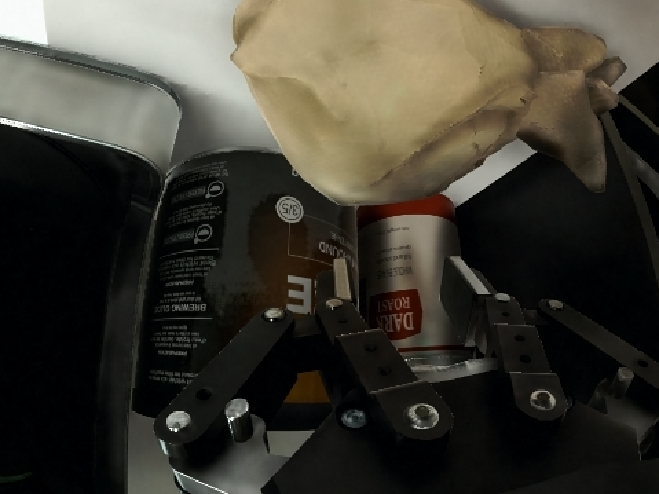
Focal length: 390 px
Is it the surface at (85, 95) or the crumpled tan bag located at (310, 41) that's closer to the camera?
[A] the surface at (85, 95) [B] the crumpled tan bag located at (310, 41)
[B]
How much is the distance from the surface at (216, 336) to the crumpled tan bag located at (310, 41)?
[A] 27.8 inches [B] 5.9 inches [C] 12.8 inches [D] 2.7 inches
[B]
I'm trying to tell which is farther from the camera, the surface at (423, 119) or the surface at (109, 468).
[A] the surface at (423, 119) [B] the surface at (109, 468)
[B]
